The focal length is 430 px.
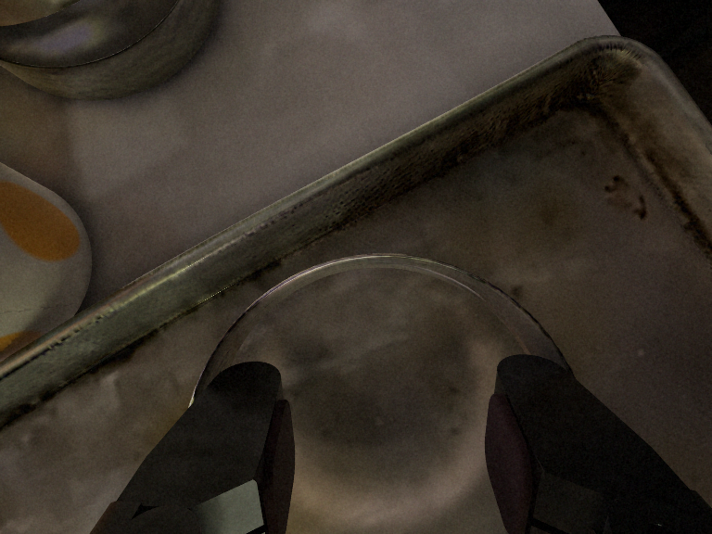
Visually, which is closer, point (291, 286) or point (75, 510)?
point (291, 286)

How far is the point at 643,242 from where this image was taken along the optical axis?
0.616 ft

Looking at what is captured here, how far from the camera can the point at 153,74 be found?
0.663 feet

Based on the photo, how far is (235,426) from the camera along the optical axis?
11.0 cm

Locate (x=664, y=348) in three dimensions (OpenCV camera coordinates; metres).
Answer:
(0.132, 0.035, 0.183)

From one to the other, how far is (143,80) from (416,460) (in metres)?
0.214

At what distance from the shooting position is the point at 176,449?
104 mm

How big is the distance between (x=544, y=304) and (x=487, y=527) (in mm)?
97

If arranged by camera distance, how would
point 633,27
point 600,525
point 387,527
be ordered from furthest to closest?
1. point 633,27
2. point 387,527
3. point 600,525

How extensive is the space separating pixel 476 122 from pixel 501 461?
0.416 ft

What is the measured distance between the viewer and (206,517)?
3.63 inches

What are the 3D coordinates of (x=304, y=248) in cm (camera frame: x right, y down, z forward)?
(-2.3, -0.8, 19.0)

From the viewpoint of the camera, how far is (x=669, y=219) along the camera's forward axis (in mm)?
188

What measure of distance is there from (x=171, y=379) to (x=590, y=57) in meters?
0.222

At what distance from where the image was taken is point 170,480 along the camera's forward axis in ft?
0.314

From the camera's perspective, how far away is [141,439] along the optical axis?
7.23 inches

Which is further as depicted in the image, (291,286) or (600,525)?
(291,286)

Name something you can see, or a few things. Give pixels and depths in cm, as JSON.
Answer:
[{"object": "ring mold", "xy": [516, 324], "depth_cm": 14.6}]
